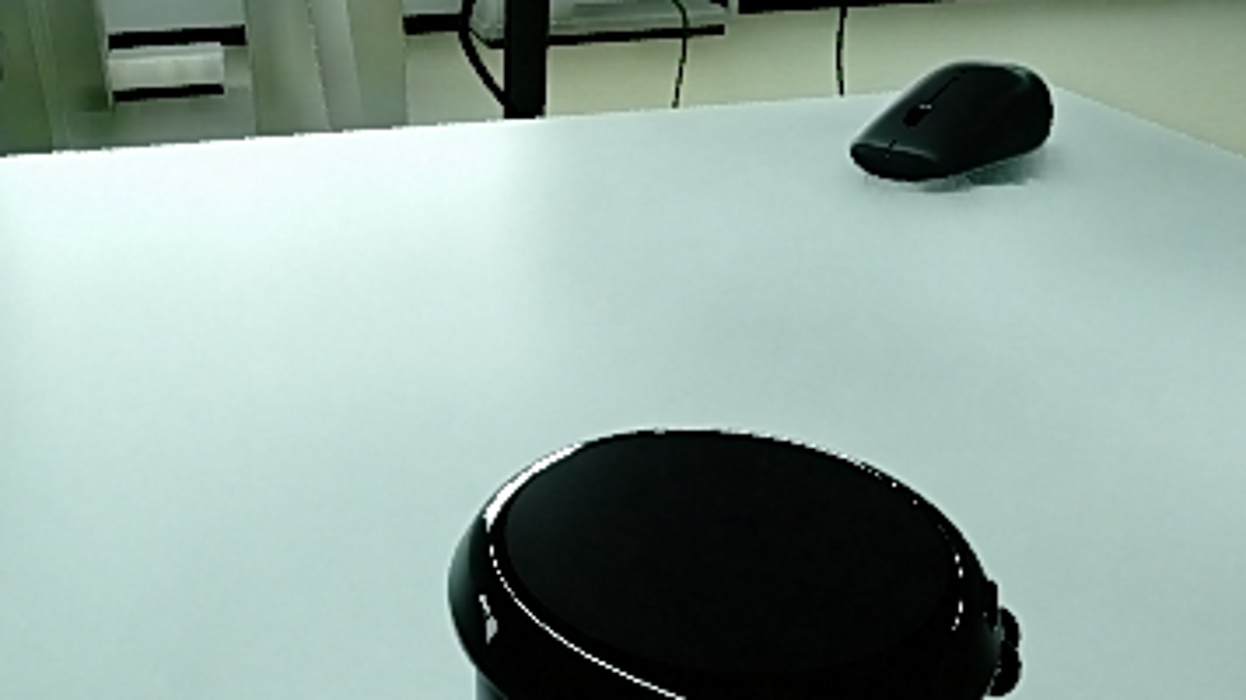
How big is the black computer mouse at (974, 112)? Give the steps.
Physical size ≈ 8.7 cm
Endpoints: (850, 150), (1049, 91)
Size in pixels = √((1049 − 850)² + (150 − 91)²) = 208 px
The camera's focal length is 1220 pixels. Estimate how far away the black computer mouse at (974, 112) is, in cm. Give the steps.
Depth = focal length × physical size ÷ size in pixels = 1220 × 8.7 ÷ 208 = 51.0 cm
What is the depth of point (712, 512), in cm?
9.5
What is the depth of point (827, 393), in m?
0.351
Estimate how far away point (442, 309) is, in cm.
41.0
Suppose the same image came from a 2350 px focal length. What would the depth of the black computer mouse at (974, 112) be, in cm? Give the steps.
Depth = focal length × physical size ÷ size in pixels = 2350 × 8.7 ÷ 208 = 98.3 cm
